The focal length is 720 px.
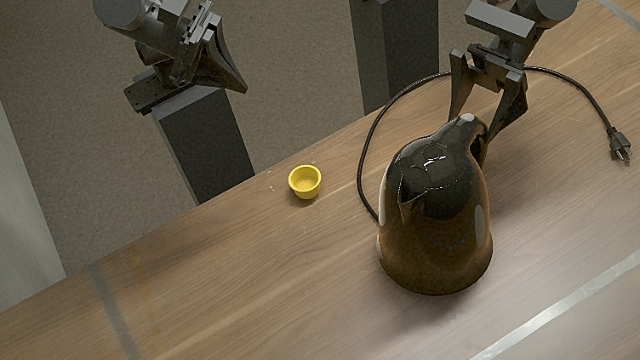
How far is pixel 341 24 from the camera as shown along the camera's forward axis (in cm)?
271.3

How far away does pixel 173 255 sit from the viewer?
1.174m

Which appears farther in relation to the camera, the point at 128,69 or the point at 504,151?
the point at 128,69

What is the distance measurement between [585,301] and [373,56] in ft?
2.627

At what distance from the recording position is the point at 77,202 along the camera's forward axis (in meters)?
2.392

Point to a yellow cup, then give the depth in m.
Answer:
(311,174), 1.213 m

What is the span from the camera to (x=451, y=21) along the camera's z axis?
2639 mm

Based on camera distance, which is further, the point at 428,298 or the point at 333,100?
the point at 333,100

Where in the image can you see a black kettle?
[445,193]

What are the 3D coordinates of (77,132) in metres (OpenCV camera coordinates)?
(-0.867, -0.171, 2.579)

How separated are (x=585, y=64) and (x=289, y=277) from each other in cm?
65.0

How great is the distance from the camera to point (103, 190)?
2.406 m

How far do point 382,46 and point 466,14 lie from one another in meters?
0.605

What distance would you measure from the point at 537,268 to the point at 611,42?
19.36 inches

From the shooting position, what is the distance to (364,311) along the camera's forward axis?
1.071 meters

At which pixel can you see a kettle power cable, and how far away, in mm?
(620, 143), 1151 mm

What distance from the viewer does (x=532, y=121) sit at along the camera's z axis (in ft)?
4.039

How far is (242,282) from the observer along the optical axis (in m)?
1.127

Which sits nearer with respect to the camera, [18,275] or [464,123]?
[464,123]

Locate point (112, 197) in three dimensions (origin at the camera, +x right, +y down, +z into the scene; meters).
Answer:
(-0.685, 0.056, 2.384)
